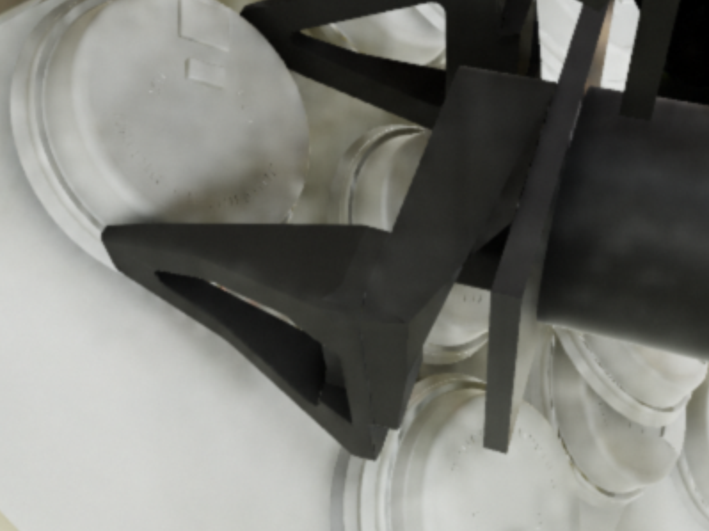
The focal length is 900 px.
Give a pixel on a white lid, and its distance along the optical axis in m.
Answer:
(82,93), 0.211 m

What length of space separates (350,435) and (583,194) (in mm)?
75

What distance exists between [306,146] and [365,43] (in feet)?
0.222

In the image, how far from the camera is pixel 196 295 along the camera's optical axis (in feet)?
0.710

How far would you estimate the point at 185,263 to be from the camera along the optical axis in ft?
0.655

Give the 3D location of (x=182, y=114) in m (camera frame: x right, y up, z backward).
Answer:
(-0.043, 0.038, -0.229)

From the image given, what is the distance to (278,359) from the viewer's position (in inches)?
8.42

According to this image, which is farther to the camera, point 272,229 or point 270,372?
point 270,372

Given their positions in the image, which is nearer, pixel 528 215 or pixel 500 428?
pixel 528 215

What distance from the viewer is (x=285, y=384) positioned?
0.214 metres

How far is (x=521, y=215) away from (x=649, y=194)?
3.0 cm

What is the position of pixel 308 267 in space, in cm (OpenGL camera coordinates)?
(-0.9, 0.0, -17.3)

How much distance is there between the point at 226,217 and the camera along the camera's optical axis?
230 mm

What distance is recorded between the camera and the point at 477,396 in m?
0.268

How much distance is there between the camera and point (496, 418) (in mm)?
200

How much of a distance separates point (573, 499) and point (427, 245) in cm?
14.7

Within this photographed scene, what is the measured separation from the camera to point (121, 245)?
0.690ft

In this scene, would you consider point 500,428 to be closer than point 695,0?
Yes
